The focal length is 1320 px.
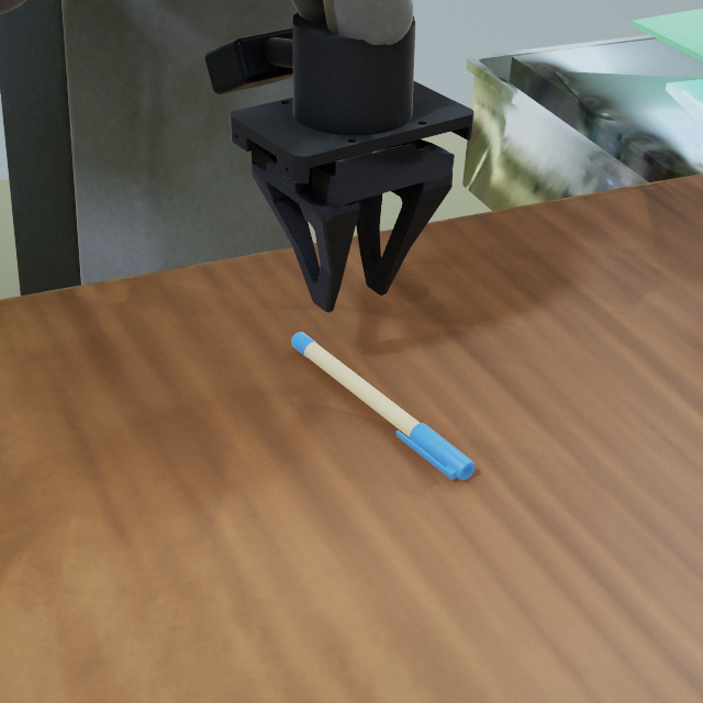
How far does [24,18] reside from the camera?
38.15 inches

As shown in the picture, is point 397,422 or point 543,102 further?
point 543,102

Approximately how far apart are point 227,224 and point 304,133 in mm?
354

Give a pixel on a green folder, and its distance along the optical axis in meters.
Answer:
(689, 24), 1.288 meters

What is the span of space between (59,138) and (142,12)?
0.661 ft

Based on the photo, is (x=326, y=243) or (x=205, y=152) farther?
(x=205, y=152)

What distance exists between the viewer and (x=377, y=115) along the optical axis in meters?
0.601

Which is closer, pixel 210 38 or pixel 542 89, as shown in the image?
pixel 210 38

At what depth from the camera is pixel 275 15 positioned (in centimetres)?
89.8

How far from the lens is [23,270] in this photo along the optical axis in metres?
1.114

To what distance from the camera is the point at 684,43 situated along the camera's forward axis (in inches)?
48.76

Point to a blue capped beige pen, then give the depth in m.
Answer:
[395,415], 0.657 m

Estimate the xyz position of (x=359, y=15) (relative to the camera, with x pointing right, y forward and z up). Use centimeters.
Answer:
(0.4, 56.8, 14.5)

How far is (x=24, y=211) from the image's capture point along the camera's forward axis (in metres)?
1.075

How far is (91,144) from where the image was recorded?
0.901 m

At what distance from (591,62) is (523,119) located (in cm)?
12.0

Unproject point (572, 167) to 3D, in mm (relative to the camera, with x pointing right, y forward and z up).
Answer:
(182, 1081, 151)

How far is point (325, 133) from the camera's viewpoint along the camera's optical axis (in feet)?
1.985

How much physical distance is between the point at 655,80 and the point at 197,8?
491 mm
